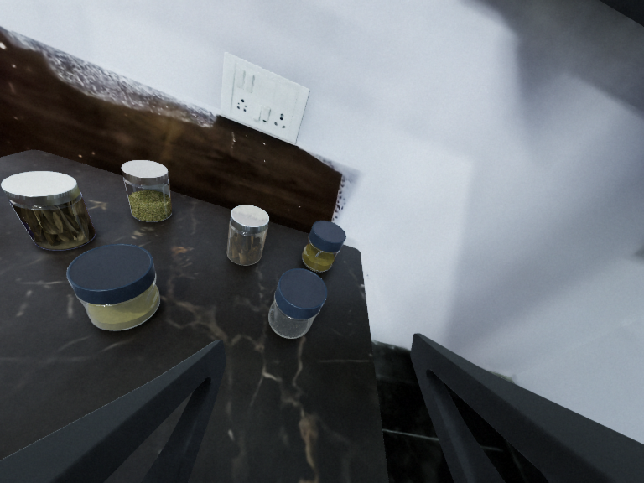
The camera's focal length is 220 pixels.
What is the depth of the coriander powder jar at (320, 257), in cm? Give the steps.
Physical size ~ 8.3 cm
Opposite edges: (303, 249), (333, 263)
Apparent size = sqrt((333 - 303)**2 + (263 - 249)**2) = 33 px
Depth = focal length * physical size / apparent size = 220 * 8.3 / 33 = 55.3 cm
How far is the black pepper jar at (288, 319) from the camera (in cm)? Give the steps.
Physical size ~ 7.9 cm
Opposite edges: (269, 311), (309, 328)
Apparent size = sqrt((309 - 269)**2 + (328 - 311)**2) = 43 px
Depth = focal length * physical size / apparent size = 220 * 7.9 / 43 = 40.4 cm
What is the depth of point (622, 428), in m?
0.967
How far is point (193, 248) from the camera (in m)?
0.497
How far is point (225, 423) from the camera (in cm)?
29.8
